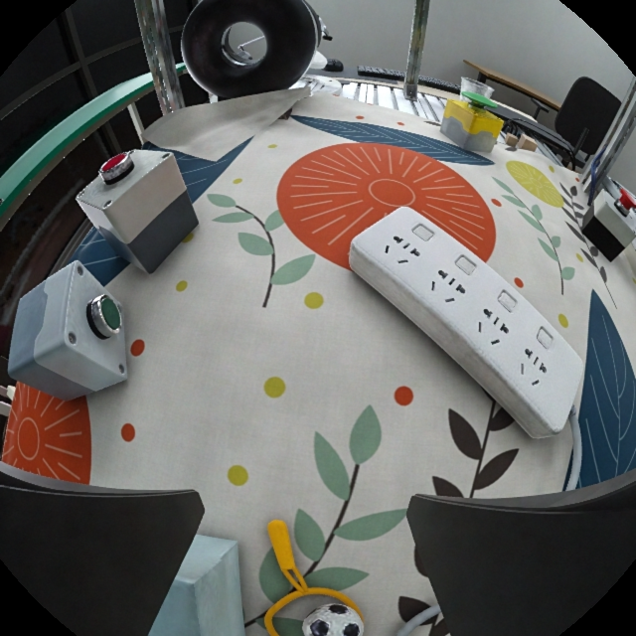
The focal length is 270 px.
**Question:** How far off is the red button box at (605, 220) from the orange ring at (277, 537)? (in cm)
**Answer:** 51.0 centimetres

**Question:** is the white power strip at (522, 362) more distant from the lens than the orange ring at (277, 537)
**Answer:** yes

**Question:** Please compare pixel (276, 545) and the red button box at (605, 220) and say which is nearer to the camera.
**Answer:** pixel (276, 545)

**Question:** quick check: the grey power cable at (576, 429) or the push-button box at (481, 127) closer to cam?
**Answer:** the grey power cable

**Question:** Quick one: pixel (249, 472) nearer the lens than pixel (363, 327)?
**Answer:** yes

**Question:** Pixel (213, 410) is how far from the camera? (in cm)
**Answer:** 16.2 centimetres

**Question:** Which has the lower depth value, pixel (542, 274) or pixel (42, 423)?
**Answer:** pixel (42, 423)

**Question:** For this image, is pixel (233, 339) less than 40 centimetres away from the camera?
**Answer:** yes

